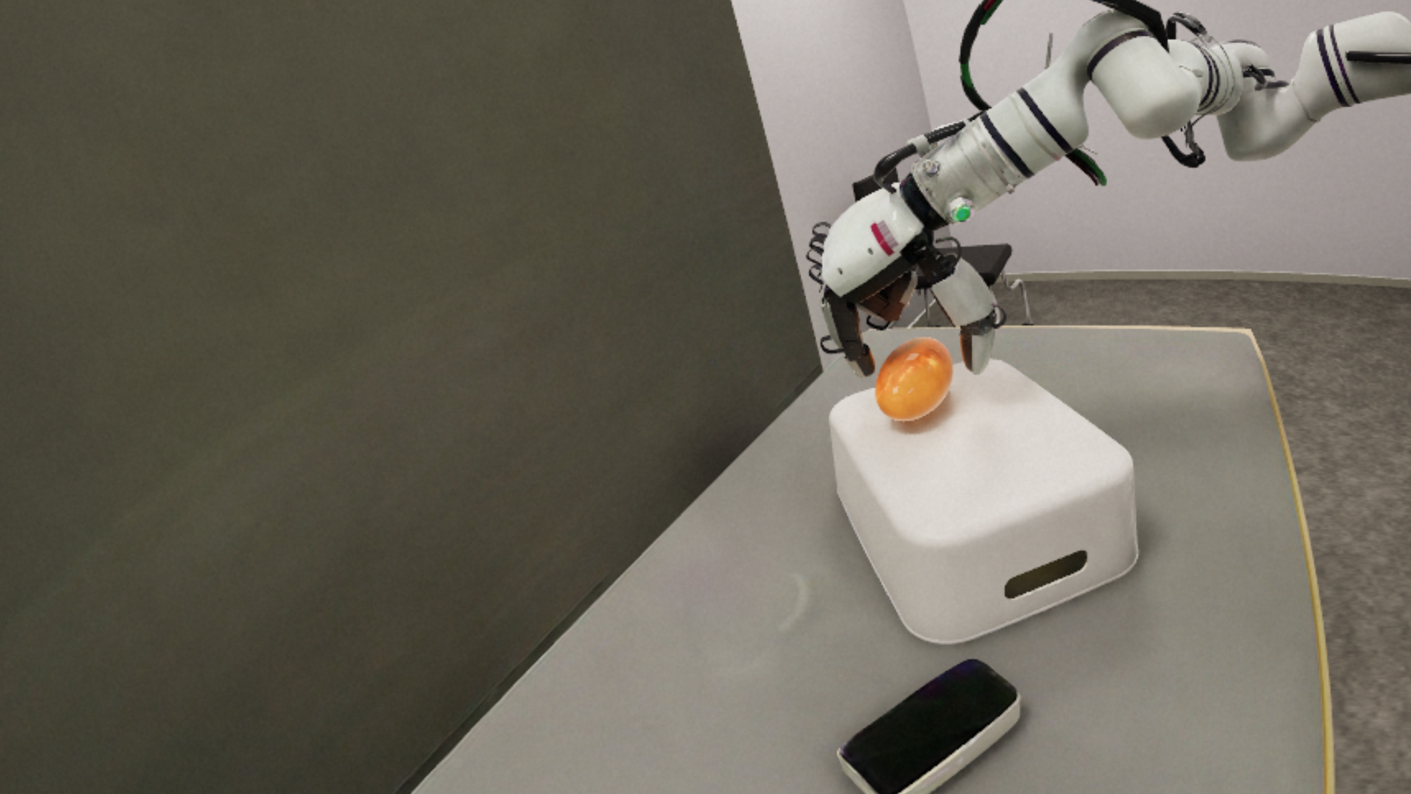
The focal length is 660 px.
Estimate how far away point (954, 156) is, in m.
0.418
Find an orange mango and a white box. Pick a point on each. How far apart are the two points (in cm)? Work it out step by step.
Orange mango: at (921, 365), depth ≈ 53.2 cm
White box: at (995, 507), depth ≈ 42.8 cm
Offset across the image ≈ 11.3 cm
Depth offset = 53.2 − 42.8 = 10.4 cm
Straight-line distance = √(offset across the image² + depth offset²) = √(11.3² + 10.4²) = 15.4 cm
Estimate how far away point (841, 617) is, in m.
0.501
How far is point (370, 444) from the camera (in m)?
0.507
